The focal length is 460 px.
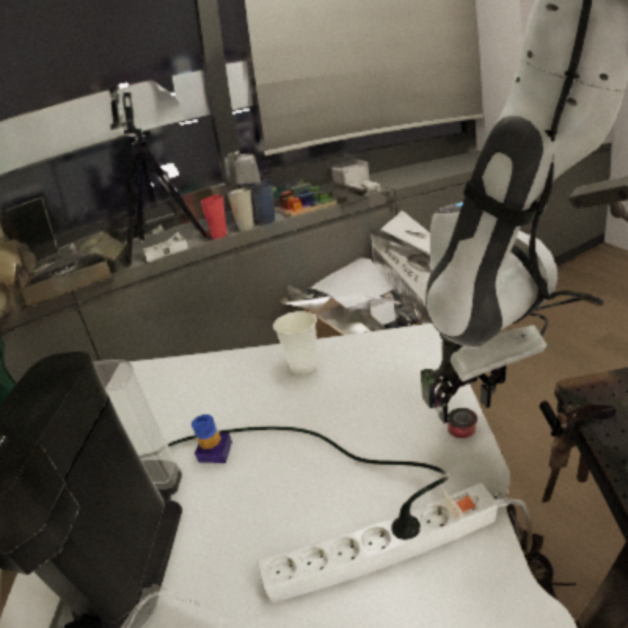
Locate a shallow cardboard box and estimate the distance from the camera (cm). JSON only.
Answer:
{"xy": [46, 281], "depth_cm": 140.2}

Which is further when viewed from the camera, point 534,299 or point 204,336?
point 204,336

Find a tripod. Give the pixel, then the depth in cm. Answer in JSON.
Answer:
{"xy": [143, 157], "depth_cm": 155.1}

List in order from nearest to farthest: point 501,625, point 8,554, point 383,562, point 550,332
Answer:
point 8,554 < point 501,625 < point 383,562 < point 550,332

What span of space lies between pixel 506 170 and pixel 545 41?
0.13 meters

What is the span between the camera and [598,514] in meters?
1.22

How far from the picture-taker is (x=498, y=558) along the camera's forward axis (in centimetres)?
51.4

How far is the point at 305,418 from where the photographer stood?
0.84 m

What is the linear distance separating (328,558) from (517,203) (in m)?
0.46

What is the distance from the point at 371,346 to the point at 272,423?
0.982 ft

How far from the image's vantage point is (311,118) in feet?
6.35

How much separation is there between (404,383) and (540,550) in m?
0.84

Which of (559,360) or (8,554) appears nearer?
(8,554)

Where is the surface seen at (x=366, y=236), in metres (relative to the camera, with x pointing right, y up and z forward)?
(0.224, 0.334, 1.954)

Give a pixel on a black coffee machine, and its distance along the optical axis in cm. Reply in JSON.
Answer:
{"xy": [30, 489], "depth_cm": 37.8}

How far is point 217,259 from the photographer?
1679 mm

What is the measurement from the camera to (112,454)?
1.803 ft

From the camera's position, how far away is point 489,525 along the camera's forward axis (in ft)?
1.85

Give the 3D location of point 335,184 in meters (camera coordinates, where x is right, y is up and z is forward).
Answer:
(0.093, 0.596, 2.072)

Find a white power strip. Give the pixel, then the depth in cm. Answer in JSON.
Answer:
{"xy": [305, 564], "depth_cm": 53.9}

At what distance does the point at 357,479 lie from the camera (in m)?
0.69
